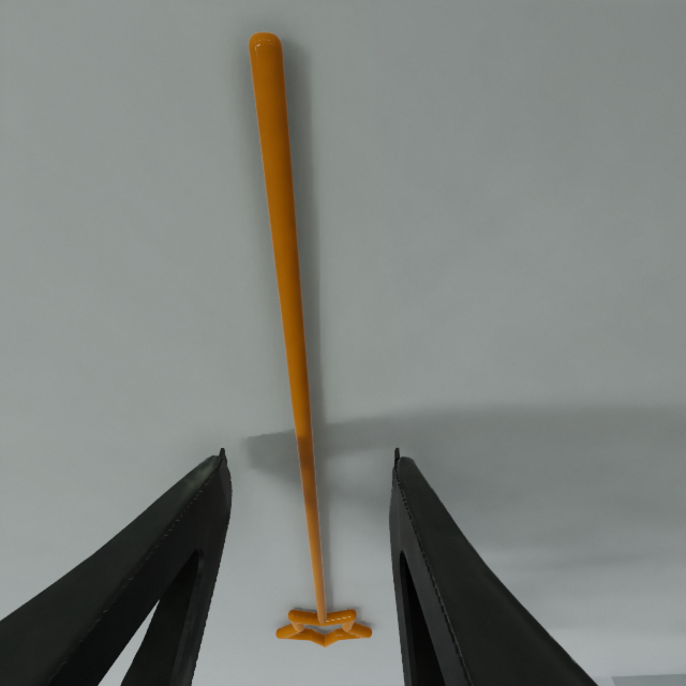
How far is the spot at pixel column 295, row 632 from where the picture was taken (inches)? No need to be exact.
Somewhere near 7 in.

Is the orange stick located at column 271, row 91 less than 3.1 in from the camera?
yes

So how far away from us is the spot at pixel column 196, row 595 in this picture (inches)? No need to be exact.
About 3 in from the camera.

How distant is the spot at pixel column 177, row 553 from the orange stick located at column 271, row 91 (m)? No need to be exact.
Approximately 0.07 m.

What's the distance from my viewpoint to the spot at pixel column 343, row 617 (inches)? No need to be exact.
It's roughly 7 in from the lens.

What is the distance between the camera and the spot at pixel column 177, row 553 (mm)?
That's 63 mm.

